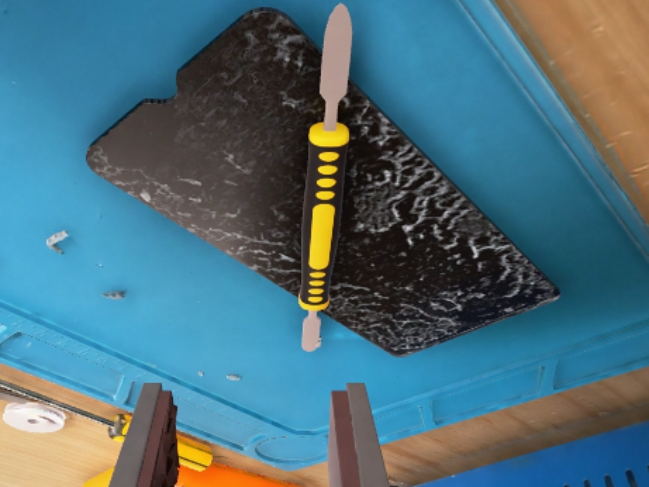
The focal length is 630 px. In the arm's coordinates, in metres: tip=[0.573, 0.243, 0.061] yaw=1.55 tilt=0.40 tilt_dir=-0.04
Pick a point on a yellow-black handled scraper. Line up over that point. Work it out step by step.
Yellow-black handled scraper: at (335, 142)
Where the gripper would land: (262, 152)
Gap right in the picture ≈ 0.019 m
Gap up in the picture ≈ 0.011 m
Picture right, in the arm's axes = (cos(yaw), sin(yaw)) = (cos(1.55), sin(1.55)) = (0.021, 1.000)
Picture up, in the arm's axes = (-sin(yaw), cos(yaw)) = (-1.000, 0.021)
Move = gap right × picture right + gap up × picture up = 0.019 × (0.021, 1.000) + 0.011 × (-1.000, 0.021) = (-0.011, 0.019) m
Target = tip + move = (0.573, 0.243) + (-0.011, 0.019) = (0.562, 0.262) m
Distance to move = √((-0.011)² + 0.019²) = 0.022 m
Already lined up (within 0.02 m)? 0.022 ≥ 0.02, so no
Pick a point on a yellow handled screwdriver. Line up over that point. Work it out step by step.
Yellow handled screwdriver: at (114, 429)
Where the gripper would land: (262, 152)
Gap right in the picture ≈ -0.080 m
Gap up in the picture ≈ -0.191 m
Picture right, in the arm's axes = (cos(yaw), sin(yaw)) = (cos(1.55), sin(1.55)) = (0.021, 1.000)
Picture up, in the arm's axes = (-sin(yaw), cos(yaw)) = (-1.000, 0.021)
Move = gap right × picture right + gap up × picture up = -0.080 × (0.021, 1.000) + (-0.191) × (-1.000, 0.021) = (0.189, -0.084) m
Target = tip + move = (0.573, 0.243) + (0.189, -0.084) = (0.762, 0.159) m
Distance to move = √(0.189² + (-0.084)²) = 0.207 m
Already lined up (within 0.02 m)? 0.207 ≥ 0.02, so no
